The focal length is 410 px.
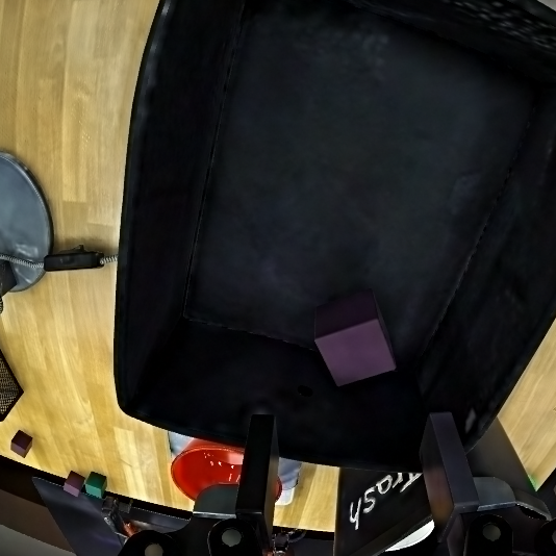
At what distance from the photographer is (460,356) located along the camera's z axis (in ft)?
0.505

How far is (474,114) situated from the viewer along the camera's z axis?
0.132m

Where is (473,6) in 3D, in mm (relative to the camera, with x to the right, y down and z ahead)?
(50, -75, 85)

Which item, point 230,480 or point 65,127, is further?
point 230,480

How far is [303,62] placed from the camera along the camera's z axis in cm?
13.2

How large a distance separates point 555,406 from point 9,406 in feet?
2.161

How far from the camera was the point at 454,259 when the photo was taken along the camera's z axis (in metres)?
0.161

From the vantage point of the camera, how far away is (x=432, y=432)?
0.363 feet

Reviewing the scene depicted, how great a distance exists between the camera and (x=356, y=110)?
5.42 inches

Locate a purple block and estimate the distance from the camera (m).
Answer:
(356, 328), 0.147 m

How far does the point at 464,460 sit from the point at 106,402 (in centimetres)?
43.5

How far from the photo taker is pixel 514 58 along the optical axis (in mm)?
115

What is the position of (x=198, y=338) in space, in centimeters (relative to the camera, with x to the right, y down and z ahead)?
(-3.6, 2.7, 18.3)

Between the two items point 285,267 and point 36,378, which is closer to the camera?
point 285,267

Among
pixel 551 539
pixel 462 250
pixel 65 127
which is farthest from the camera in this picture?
pixel 65 127

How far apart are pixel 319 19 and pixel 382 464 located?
0.166 m

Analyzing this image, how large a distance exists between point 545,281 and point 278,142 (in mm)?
104

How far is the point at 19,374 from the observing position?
43.7 cm
